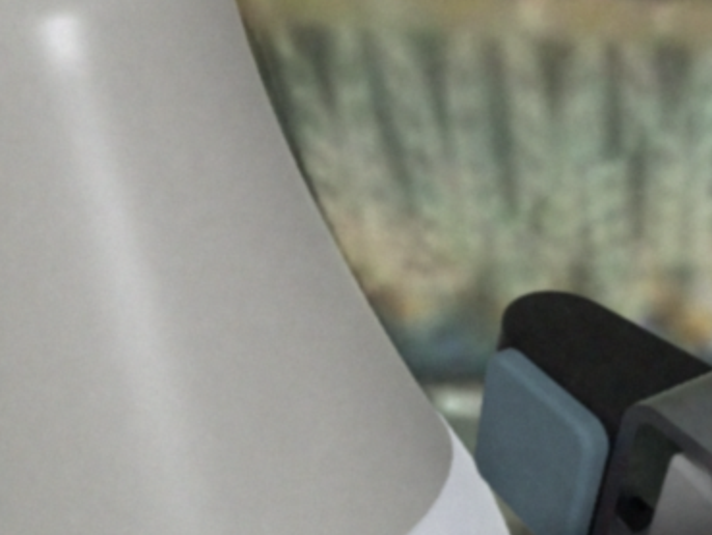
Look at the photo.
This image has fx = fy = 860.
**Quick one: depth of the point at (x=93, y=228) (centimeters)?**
Approximately 9.6 centimeters

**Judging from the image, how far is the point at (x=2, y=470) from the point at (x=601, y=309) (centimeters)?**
Approximately 7.9 centimeters

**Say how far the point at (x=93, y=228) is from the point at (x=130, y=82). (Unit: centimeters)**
Approximately 1.7 centimeters

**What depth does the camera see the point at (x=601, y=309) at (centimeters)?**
Approximately 11.6 centimeters

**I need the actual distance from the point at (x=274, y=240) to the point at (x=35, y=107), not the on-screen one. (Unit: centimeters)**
Approximately 3.2 centimeters

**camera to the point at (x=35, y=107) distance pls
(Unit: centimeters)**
Approximately 9.4 centimeters

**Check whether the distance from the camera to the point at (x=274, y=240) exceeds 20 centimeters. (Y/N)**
N

